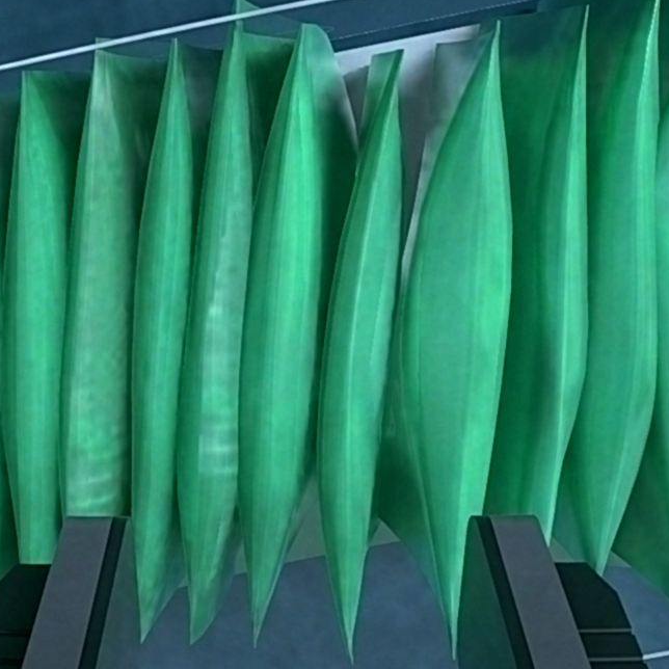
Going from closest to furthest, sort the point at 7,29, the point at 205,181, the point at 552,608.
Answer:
the point at 552,608
the point at 205,181
the point at 7,29

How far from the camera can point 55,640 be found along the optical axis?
0.352 feet

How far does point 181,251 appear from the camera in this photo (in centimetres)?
17.5

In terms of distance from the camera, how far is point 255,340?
0.177 m

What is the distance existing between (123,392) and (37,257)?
2.5cm

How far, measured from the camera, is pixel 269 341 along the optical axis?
0.176 metres

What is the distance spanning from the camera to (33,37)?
9.73 inches

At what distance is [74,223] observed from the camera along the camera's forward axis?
0.572ft

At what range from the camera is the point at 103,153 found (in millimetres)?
170

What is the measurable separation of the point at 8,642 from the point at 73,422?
6.8 centimetres

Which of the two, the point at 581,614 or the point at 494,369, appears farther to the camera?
the point at 494,369

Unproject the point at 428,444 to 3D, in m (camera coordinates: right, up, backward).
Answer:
(0.014, -0.017, -0.183)

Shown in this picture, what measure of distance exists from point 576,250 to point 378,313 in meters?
0.030

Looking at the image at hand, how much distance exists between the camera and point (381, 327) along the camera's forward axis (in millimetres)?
180

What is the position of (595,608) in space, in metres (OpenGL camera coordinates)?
(0.026, -0.027, -0.120)

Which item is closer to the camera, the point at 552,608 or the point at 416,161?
the point at 552,608

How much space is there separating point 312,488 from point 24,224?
84 millimetres

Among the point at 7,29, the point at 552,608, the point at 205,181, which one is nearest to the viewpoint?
the point at 552,608

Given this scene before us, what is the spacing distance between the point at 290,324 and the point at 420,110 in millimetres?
91

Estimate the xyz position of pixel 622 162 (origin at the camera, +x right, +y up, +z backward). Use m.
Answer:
(0.041, 0.024, -0.172)

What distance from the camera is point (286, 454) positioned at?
0.596 ft

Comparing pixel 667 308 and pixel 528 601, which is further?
pixel 667 308

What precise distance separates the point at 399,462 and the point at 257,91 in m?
0.077
